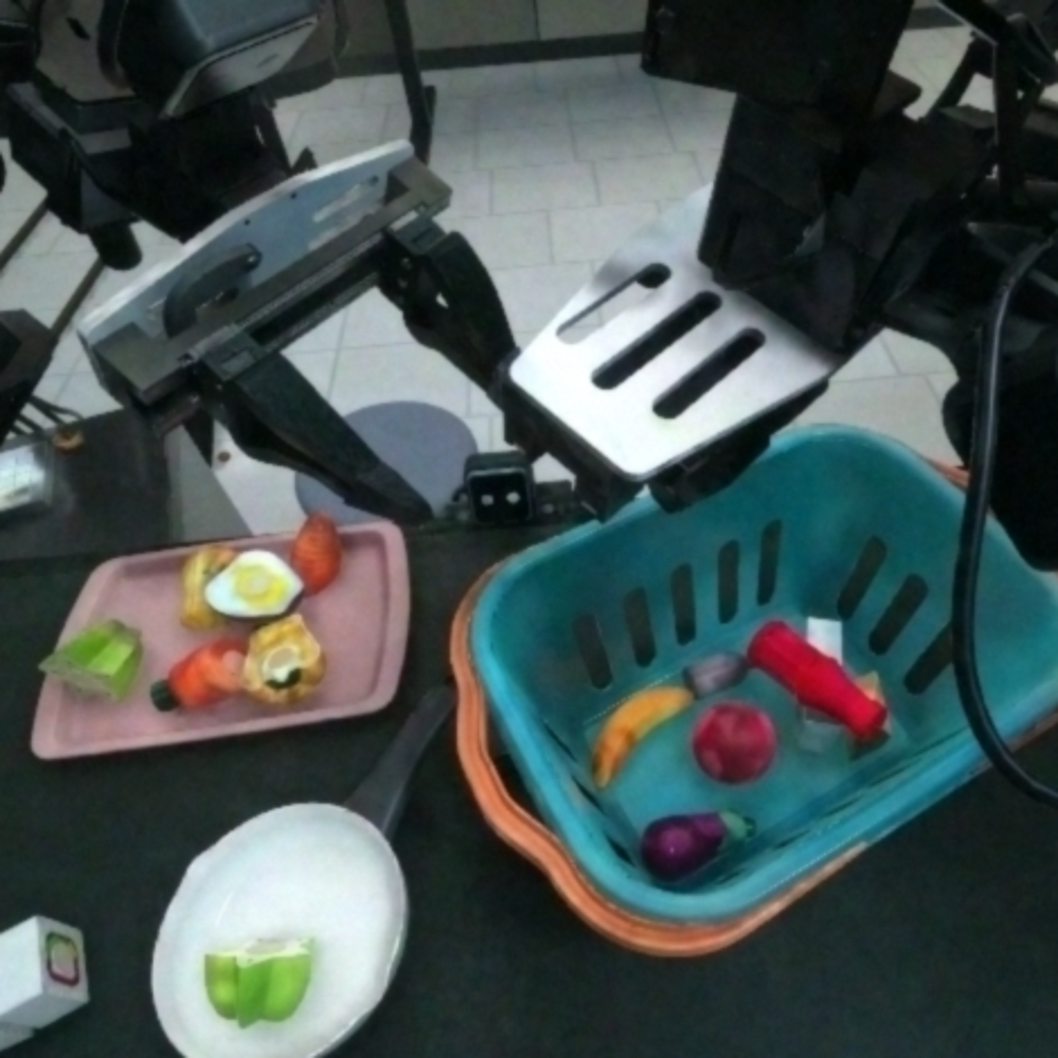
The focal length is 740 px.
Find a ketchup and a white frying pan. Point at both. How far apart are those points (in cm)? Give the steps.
Ketchup: at (845, 698), depth ≈ 36.8 cm
White frying pan: at (345, 852), depth ≈ 39.5 cm
Gap in the image plane ≈ 27.3 cm
Depth gap = 39.5 - 36.8 = 2.7 cm
Distance = sqrt(gap in the image plane^2 + depth gap^2) = sqrt(27.3^2 + 2.7^2) = 27.4 cm
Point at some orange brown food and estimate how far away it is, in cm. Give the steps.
Pixel: (617, 734)
Edges: (592, 768), (673, 686)
Span in the image = sqrt((673 - 592)^2 + (768 - 686)^2) = 115 px
Actual span ≈ 6.6 cm
Depth = focal length * actual span / span in the image = 740 * 6.6 / 115 = 42.5 cm
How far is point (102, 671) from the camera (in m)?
0.435
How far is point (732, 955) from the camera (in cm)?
36.1
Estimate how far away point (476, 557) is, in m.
0.521
